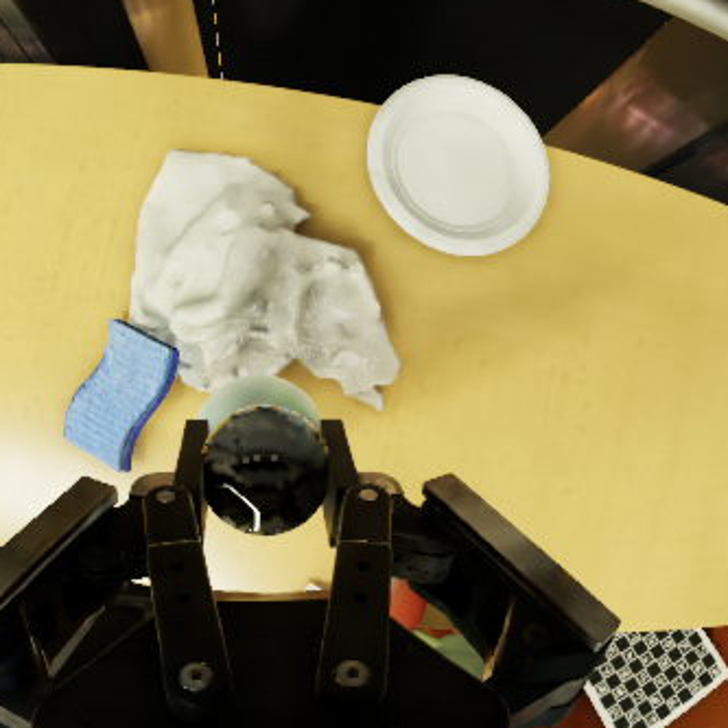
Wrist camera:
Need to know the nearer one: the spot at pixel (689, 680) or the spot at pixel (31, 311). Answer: The spot at pixel (689, 680) and the spot at pixel (31, 311) differ in depth, and the closer of them is the spot at pixel (31, 311).
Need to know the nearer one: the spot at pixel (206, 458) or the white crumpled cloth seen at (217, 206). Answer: The spot at pixel (206, 458) and the white crumpled cloth seen at (217, 206) differ in depth, and the closer of them is the spot at pixel (206, 458).
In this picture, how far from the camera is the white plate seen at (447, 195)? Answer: The white plate seen at (447, 195) has a depth from the camera of 502 millimetres.
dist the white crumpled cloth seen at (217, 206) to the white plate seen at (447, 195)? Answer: Measured point to point, the white crumpled cloth seen at (217, 206) and the white plate seen at (447, 195) are 201 millimetres apart.
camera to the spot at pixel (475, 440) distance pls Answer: The spot at pixel (475, 440) appears at a camera distance of 503 millimetres.
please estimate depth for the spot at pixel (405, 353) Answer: Relative to the camera, the spot at pixel (405, 353) sits at a depth of 495 millimetres.
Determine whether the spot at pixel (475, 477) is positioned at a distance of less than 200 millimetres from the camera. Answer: no
